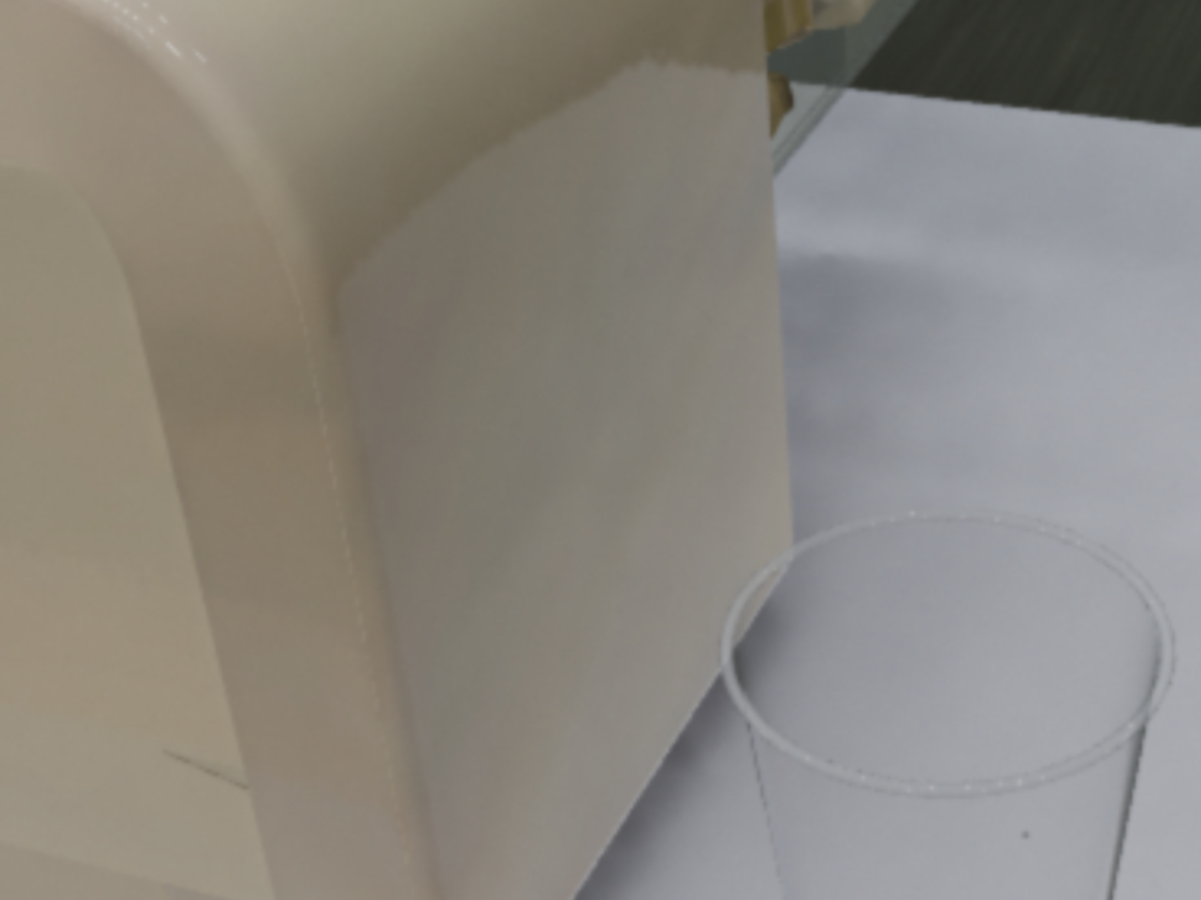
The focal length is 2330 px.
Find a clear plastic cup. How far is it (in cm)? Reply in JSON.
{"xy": [931, 797], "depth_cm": 33.9}
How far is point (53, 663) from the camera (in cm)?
36.9
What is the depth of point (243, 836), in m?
0.38
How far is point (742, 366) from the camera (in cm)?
45.7
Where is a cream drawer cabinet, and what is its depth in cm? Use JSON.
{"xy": [269, 507], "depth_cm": 33.1}
